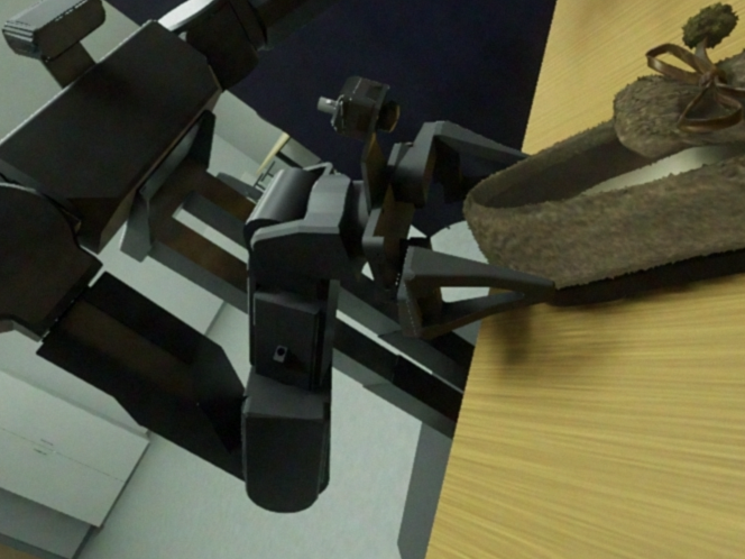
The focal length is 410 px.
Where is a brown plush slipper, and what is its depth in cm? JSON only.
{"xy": [721, 175], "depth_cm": 17.1}
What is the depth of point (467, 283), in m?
0.220
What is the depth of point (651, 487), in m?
0.178
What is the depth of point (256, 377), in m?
0.420
